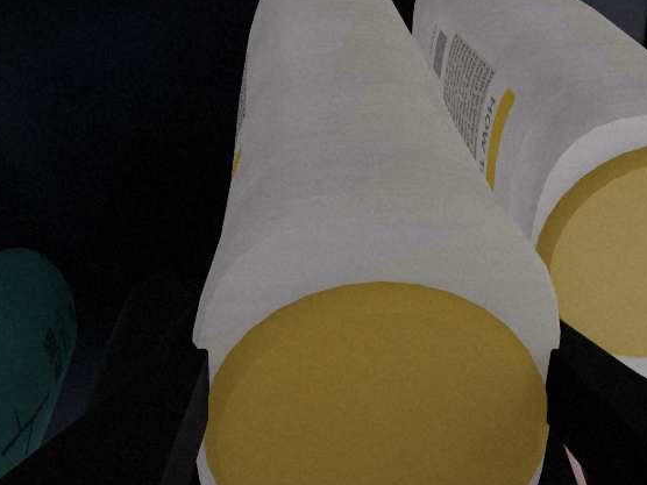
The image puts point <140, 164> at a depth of 328 mm.
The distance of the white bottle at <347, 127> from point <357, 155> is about 10 mm.
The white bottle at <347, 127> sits 118 mm from the camera.
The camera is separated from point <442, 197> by 98 mm.
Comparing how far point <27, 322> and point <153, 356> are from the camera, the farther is point <27, 322>.
